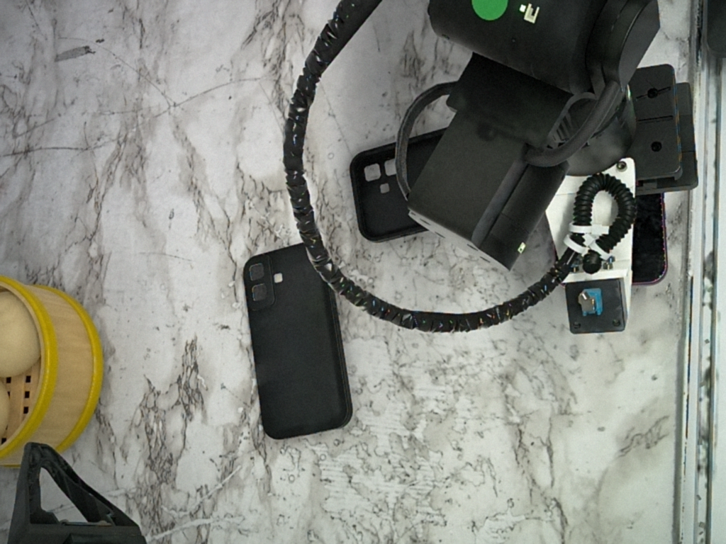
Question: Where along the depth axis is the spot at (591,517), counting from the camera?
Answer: 61.1 centimetres

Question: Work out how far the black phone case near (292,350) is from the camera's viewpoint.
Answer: 70.6 centimetres

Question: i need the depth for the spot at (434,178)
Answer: 40.5 centimetres

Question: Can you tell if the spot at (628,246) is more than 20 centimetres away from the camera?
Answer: yes

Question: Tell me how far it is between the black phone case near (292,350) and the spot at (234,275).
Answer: 9.0 centimetres

